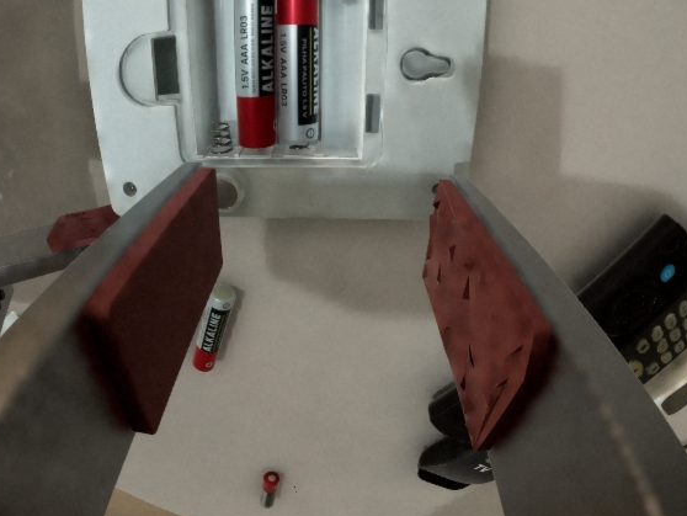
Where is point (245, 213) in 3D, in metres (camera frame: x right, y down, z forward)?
(-0.026, -0.012, 0.105)

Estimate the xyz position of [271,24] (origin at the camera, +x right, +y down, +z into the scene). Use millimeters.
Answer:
(-16, -55, 84)

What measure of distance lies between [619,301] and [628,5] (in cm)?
11.2

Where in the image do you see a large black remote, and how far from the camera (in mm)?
(678, 318), 146 mm

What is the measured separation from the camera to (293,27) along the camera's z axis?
82mm

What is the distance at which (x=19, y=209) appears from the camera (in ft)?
0.427

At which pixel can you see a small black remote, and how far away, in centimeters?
(670, 245), 12.6 centimeters

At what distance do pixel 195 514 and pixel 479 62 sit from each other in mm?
361

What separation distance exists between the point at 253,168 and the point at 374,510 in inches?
10.89

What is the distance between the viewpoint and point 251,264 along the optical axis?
0.147m

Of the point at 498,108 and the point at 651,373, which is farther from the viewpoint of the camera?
the point at 651,373

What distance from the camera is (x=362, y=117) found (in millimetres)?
94

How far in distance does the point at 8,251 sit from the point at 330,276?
11.1cm

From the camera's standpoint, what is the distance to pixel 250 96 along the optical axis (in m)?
0.091

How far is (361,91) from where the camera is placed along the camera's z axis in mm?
96

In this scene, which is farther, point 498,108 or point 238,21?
point 498,108

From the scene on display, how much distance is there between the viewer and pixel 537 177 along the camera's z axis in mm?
131

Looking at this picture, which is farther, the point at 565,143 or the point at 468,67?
the point at 565,143

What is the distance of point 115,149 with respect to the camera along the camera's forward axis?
9.3 cm
